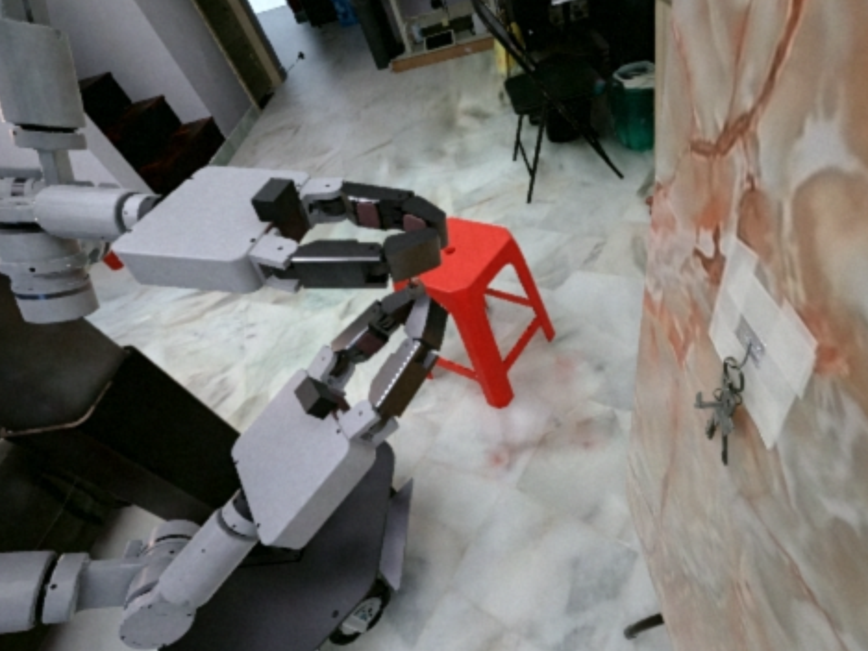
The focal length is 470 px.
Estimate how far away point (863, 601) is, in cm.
25.3
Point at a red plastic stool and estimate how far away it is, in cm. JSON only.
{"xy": [469, 274], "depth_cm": 119.6}
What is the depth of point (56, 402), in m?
0.594
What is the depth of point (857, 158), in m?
0.200
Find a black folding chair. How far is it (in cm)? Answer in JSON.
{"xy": [578, 71], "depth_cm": 201.9}
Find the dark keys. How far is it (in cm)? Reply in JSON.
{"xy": [724, 404], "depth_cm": 32.5}
